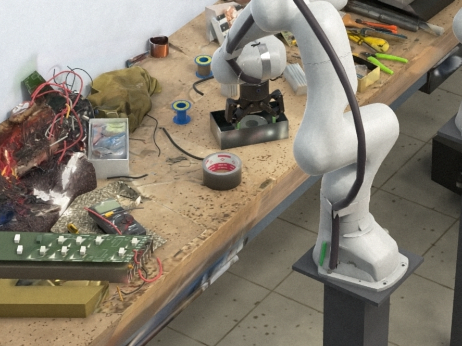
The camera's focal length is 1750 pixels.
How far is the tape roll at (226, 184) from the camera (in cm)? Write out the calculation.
True size: about 9.7 cm
Edges: (202, 171), (241, 171)
Apparent size = 241 - 202 = 39 px
Depth = focal length * true size / apparent size = 1750 * 9.7 / 39 = 435.3 cm
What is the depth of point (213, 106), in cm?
462.0
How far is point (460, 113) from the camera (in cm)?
448.0
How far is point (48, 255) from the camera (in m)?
4.047
